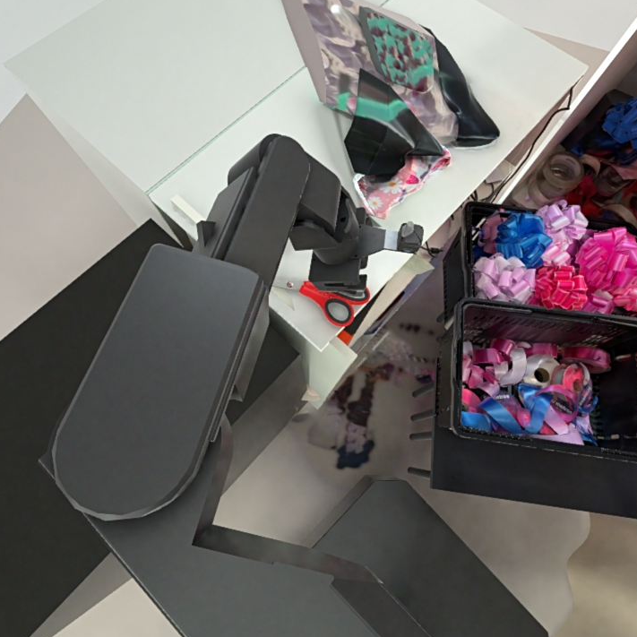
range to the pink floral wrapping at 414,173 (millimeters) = 674
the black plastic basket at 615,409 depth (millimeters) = 854
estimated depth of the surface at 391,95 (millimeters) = 684
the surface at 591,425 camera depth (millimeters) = 909
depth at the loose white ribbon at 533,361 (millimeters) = 908
